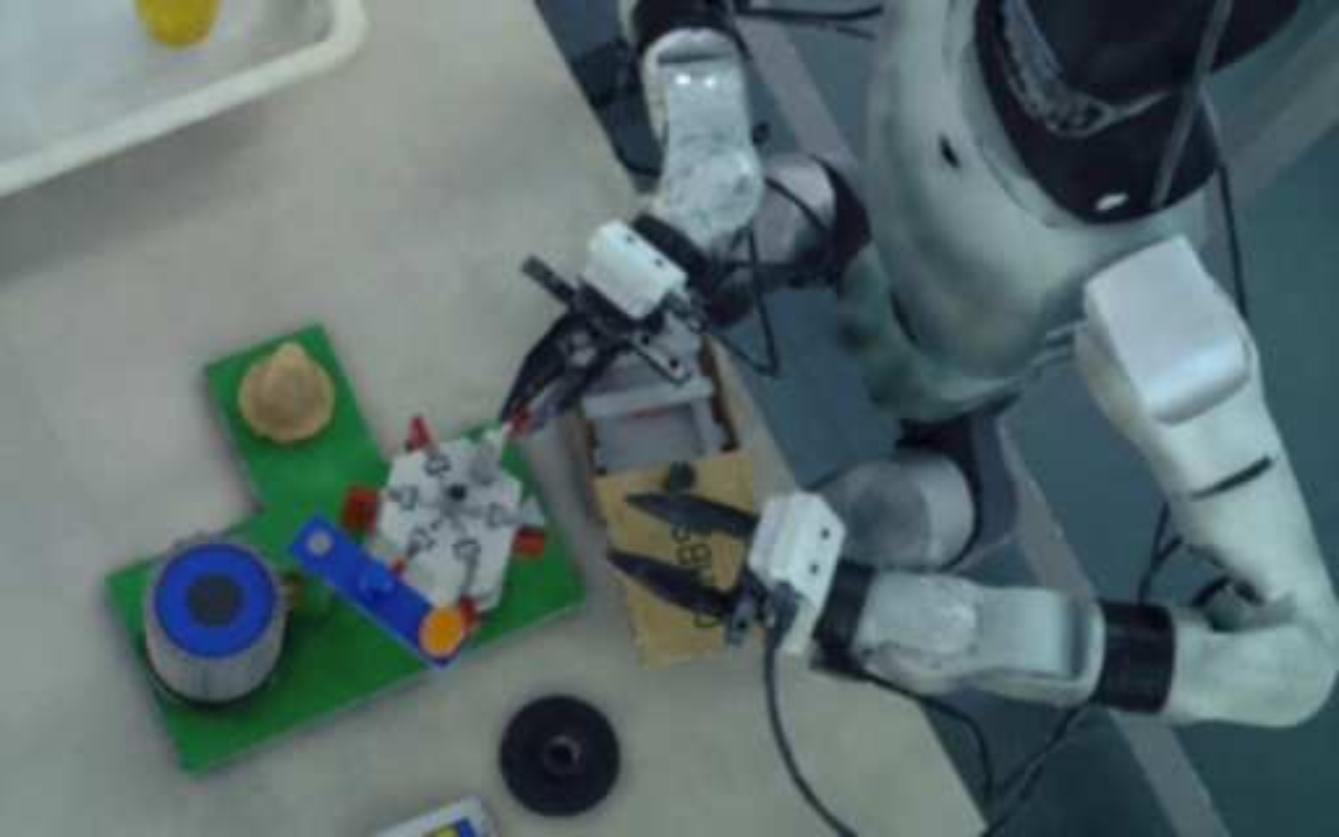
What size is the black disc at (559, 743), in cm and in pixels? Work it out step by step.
Real size ~ 7.2 cm
Edges: (559, 695), (559, 818)
Size in the image = 818 - 695 = 123 px
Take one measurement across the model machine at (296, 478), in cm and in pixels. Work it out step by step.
Real size ~ 22.4 cm
Edges: (242, 350), (387, 690)
Size in the image = sqrt((387 - 242)**2 + (690 - 350)**2) = 370 px
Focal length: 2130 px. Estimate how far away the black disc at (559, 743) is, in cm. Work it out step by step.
Distance = focal length * real size / size in the image = 2130 * 7.2 / 123 = 124.7 cm
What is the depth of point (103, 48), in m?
1.289
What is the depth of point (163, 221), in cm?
131.4
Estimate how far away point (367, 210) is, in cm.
134.3
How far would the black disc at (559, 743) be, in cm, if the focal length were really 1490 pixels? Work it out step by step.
Distance = focal length * real size / size in the image = 1490 * 7.2 / 123 = 87.2 cm
